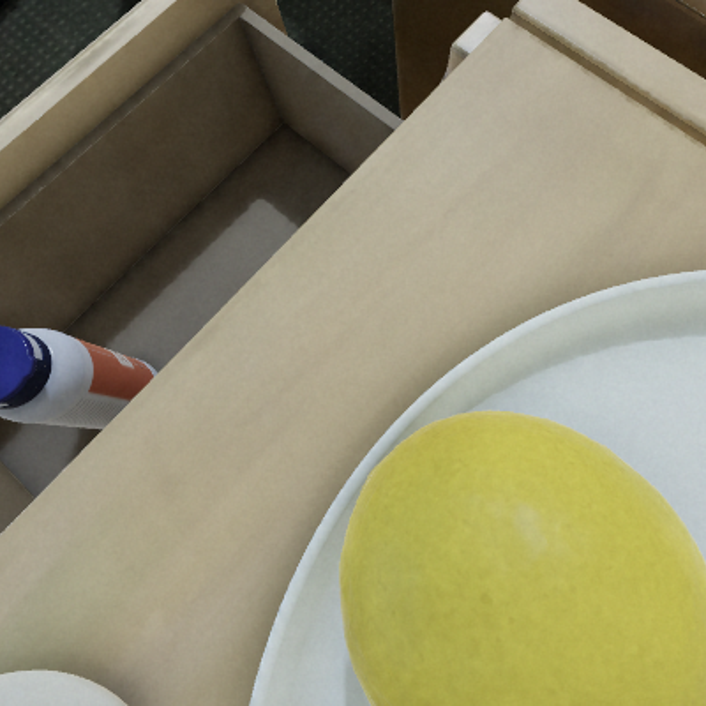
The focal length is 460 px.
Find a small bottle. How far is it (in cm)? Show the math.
Location: (82, 392)
Edge pixels: (59, 425), (88, 342)
Span in pixels = sqrt((88 - 59)**2 + (425 - 342)**2) = 88 px
True span ~ 4.7 cm
Depth = focal length * true span / span in pixels = 460 * 4.7 / 88 = 24.6 cm
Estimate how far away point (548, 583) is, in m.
0.063
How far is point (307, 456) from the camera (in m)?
0.140
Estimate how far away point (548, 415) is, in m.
0.134
